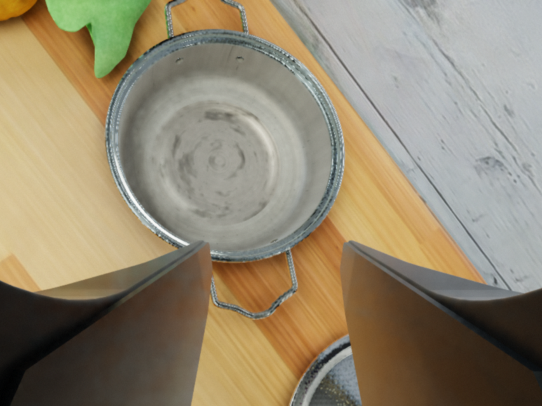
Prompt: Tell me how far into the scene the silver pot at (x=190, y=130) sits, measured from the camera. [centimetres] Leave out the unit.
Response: 23.1

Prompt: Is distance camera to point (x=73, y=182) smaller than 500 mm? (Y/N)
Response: Y

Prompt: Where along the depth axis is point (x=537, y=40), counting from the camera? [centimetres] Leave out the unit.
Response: 17.0

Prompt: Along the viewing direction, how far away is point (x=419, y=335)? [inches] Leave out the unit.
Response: 2.7

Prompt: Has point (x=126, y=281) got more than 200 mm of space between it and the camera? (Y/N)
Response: N

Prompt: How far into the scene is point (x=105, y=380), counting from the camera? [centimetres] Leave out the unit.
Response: 5.8

